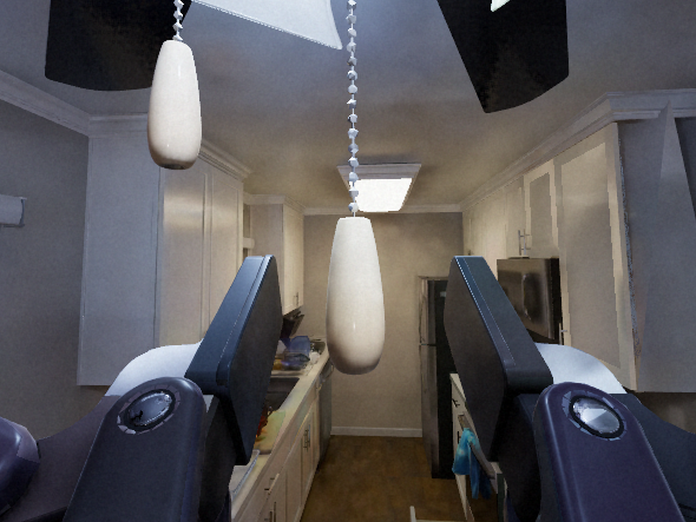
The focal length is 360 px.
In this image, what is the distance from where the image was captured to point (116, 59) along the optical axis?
515 millimetres

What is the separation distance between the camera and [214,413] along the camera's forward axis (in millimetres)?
54

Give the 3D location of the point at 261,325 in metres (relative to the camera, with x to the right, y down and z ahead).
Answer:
(-0.017, 0.013, 0.074)

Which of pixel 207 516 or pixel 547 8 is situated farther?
pixel 547 8

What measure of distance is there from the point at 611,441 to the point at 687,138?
6.155ft

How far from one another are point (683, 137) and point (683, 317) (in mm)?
698

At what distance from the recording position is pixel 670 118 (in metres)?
1.22

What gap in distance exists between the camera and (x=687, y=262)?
1241mm

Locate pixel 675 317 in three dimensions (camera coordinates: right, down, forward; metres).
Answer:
(1.144, 0.192, 1.254)

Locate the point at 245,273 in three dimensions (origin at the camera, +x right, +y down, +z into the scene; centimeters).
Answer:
(-2.2, 0.2, 7.9)

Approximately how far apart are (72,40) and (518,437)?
0.64 metres

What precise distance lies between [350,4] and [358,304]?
3.34 inches

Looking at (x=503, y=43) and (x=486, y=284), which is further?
(x=503, y=43)

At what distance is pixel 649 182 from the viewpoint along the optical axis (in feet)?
4.17

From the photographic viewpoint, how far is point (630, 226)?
1334mm

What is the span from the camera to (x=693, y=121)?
4.235 ft

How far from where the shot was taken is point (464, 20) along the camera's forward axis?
1.388 ft

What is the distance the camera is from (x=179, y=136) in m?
0.11

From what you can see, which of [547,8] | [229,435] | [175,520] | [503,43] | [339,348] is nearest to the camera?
[175,520]

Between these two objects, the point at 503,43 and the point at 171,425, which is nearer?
the point at 171,425

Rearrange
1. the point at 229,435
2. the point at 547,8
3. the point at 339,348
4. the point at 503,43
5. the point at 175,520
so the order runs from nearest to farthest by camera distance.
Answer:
1. the point at 175,520
2. the point at 229,435
3. the point at 339,348
4. the point at 547,8
5. the point at 503,43

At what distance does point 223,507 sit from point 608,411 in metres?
0.06

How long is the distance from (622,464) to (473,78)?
61.7 centimetres
